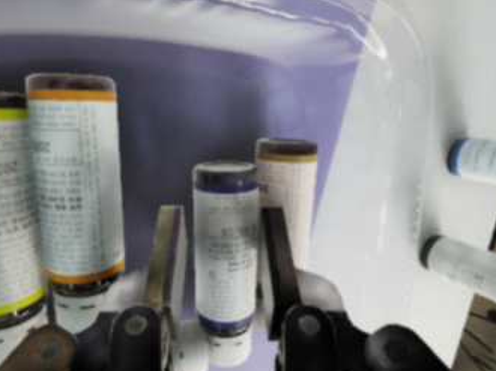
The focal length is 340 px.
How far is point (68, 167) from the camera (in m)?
0.09
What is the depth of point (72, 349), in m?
0.08
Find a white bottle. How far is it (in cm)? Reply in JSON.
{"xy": [221, 272], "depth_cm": 12.2}
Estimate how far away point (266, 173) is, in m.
0.13
